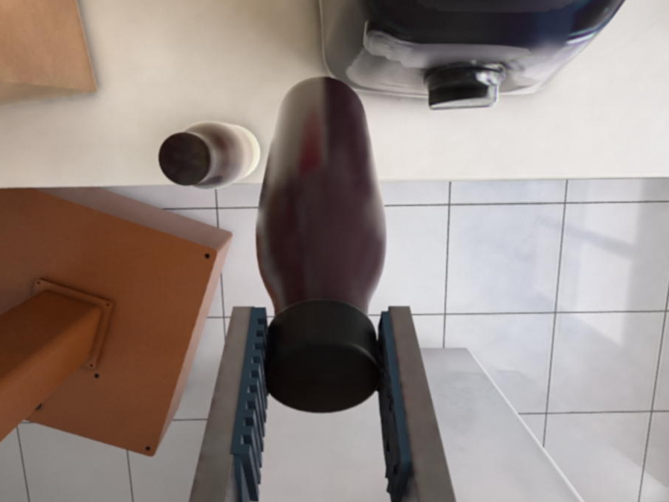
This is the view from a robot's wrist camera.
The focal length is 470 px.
Prompt: Is pixel (124, 391) more remote from the camera than the dark bottle at (321, 183)? (yes/no)
Response: Yes.

Prompt: How much distance separates the camera from pixel (44, 245)? In millimeters, please.
Response: 1036 mm.

Prompt: Which is nearer in depth, pixel (114, 287) or pixel (369, 303)?
Response: Pixel (369, 303).

Prompt: Pixel (275, 146) is how far from the camera? In millimeters, please.
Response: 200 mm.

Prompt: Say how much deeper pixel (622, 311) sits than pixel (31, 300). In millimeters, please.
Response: 433 mm.

Prompt: distance from pixel (44, 245) to the dark bottle at (321, 183)? In millimeters, please.
Response: 1089 mm.

